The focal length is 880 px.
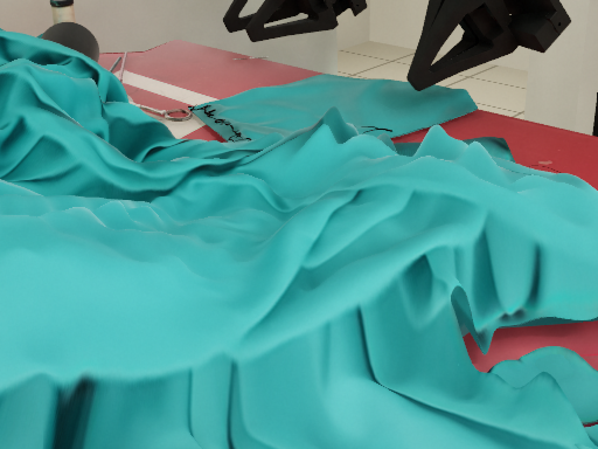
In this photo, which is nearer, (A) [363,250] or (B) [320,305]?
(B) [320,305]

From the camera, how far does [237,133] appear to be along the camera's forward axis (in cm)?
60.9

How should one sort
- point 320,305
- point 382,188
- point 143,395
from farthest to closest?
point 382,188 → point 320,305 → point 143,395

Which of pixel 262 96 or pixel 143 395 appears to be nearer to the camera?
pixel 143 395

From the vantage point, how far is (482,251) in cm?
39.1

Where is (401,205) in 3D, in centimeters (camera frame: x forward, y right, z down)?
(41.5, 4.8, -0.9)

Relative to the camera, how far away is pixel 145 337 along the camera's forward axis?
0.298 metres

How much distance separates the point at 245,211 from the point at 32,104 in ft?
0.436

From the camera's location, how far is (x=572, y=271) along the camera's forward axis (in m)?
0.383

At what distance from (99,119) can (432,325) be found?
0.269 meters

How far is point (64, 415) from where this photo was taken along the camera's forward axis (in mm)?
263

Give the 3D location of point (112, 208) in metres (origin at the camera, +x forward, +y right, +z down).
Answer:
(0.380, -0.080, -0.007)

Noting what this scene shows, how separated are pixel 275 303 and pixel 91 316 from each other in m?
0.080

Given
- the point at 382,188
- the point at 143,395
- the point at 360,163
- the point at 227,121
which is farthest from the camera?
the point at 227,121

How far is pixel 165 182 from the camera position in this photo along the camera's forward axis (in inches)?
19.04

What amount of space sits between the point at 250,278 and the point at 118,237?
0.182 feet

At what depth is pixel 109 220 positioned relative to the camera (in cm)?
37.5

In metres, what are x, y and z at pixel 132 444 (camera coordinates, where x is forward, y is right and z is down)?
(0.273, -0.051, 0.068)

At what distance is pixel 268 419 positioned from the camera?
1.010ft

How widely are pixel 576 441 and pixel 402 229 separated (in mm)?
134

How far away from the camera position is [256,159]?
51.9 cm

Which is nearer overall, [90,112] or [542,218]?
[542,218]

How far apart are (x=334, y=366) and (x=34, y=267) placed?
115mm
